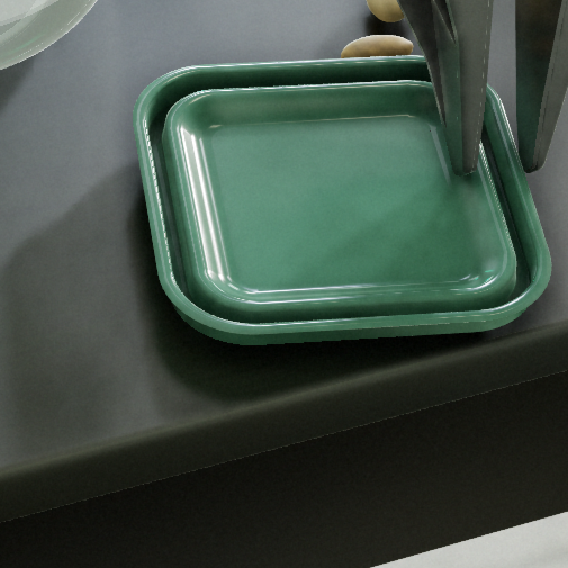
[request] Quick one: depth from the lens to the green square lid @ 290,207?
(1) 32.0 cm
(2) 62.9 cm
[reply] (2) 62.9 cm
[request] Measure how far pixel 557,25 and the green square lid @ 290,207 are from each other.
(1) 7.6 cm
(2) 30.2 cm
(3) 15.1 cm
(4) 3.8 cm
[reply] (1) 7.6 cm
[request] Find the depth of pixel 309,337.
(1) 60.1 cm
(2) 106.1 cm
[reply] (1) 60.1 cm
